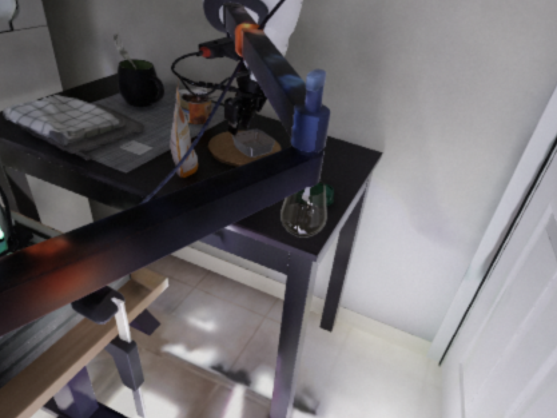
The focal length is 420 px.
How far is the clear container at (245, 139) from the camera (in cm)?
109.7
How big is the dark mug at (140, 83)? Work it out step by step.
Real span: about 13.5 cm
Edges: (140, 60), (140, 106)
Apparent span = 106 - 60 = 46 px
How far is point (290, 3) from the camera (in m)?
0.76
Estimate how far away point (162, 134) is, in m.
1.07
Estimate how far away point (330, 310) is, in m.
1.51
